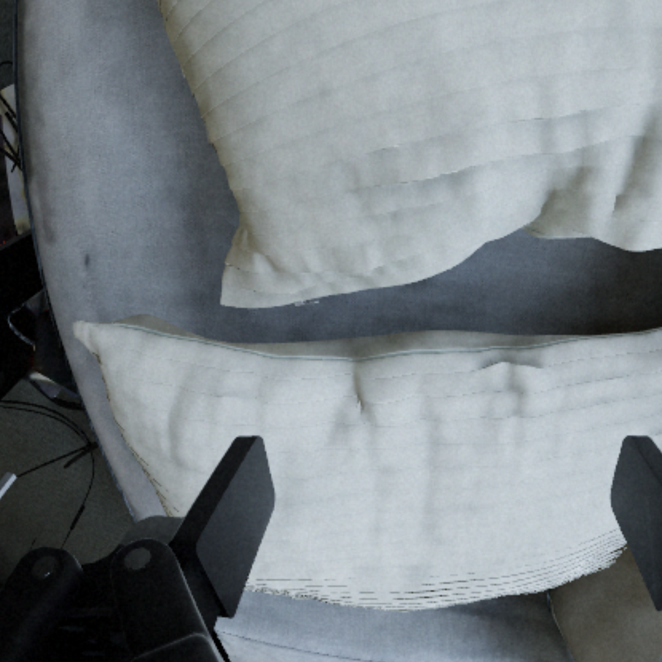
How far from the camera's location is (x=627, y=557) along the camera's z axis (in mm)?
330

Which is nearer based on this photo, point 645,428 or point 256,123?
point 256,123

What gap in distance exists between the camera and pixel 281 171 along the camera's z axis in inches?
6.24

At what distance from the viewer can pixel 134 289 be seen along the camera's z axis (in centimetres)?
34.8

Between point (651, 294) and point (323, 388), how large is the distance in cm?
25.4

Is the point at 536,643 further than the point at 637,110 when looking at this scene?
Yes

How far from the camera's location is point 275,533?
205 millimetres

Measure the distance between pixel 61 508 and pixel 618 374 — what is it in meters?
1.838

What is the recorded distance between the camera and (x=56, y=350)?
632 mm

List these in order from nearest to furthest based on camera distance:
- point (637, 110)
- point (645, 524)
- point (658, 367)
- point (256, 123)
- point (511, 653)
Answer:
point (645, 524) → point (637, 110) → point (256, 123) → point (658, 367) → point (511, 653)

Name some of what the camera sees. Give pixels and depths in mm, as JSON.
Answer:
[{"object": "white cushion", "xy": [413, 26], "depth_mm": 105}]

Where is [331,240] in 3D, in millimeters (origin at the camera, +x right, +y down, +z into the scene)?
(-1, -37, 178)

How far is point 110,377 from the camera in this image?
22.3 centimetres

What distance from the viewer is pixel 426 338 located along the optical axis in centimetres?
22.4

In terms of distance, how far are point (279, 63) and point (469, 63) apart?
0.061 m

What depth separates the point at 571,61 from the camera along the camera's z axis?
97mm

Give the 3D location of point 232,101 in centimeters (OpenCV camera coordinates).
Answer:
(-4.0, -8.6, 14.8)

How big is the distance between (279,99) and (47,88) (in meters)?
0.295
